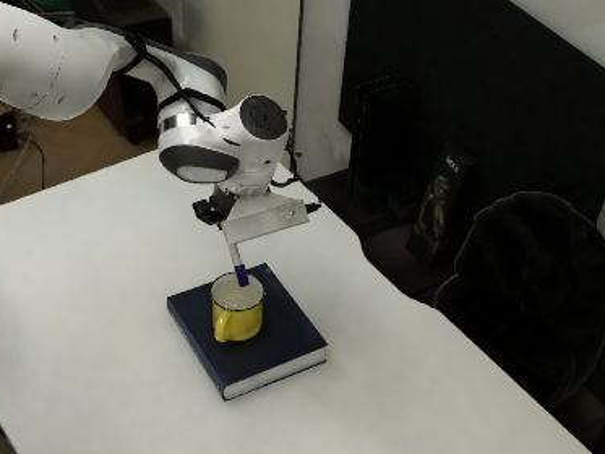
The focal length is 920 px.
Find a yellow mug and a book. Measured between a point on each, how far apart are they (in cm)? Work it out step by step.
Yellow mug: pixel (244, 312), depth: about 157.5 cm
Book: pixel (234, 365), depth: about 159.2 cm
Offset in the image plane: about 9.5 cm
Depth offset = 159.2 - 157.5 = 1.7 cm
Total distance = sqrt(offset in the image plane^2 + depth offset^2) = sqrt(9.5^2 + 1.7^2) = 9.7 cm
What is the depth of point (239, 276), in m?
1.57
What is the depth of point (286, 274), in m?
1.82
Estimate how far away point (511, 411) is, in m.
1.61
